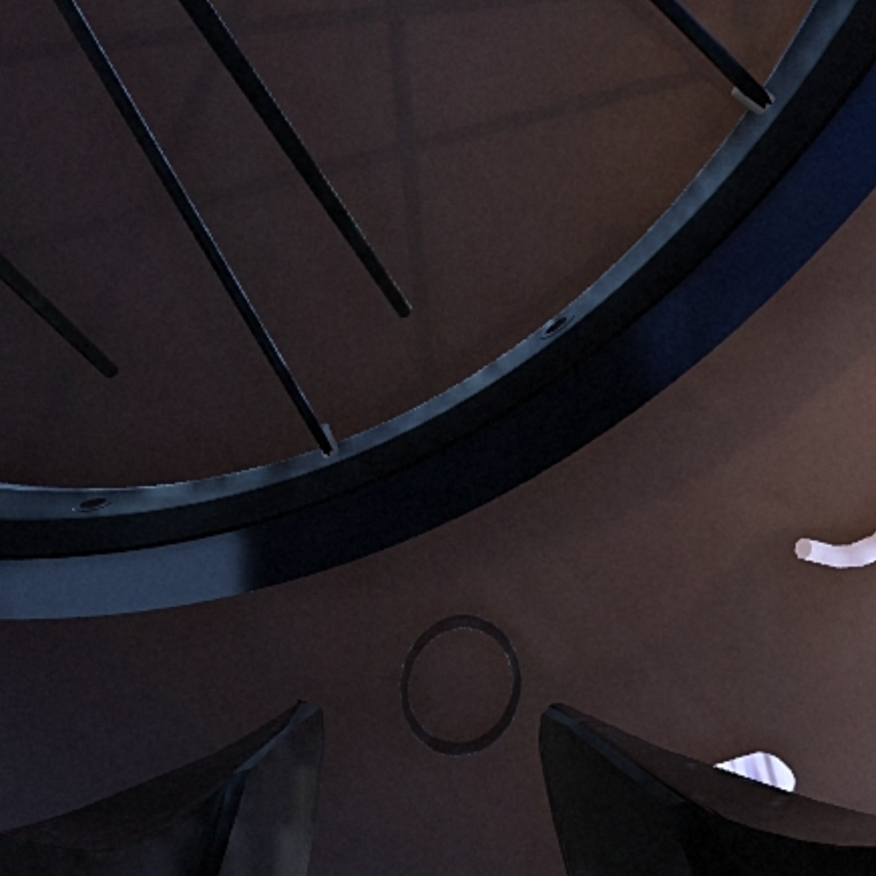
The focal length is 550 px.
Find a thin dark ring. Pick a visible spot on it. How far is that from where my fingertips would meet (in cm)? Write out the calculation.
Where the fingertips would meet: at (428, 699), depth ~ 11.2 cm
Thin dark ring: at (430, 633), depth ~ 11.5 cm
Forward = object depth - fingertip depth = 11.5 - 11.2 = 0.3 cm
Right of the fingertips ~ 0.1 cm
Down from the fingertips ~ -1.2 cm
Straight-line distance = sqrt(forward**2 + right**2 + down**2) = sqrt(0.3**2 + 0.1**2 + (-1.2)**2) = 1.2 cm
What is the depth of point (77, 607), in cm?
8.5
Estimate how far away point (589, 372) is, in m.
0.076
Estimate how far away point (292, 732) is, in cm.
8.4
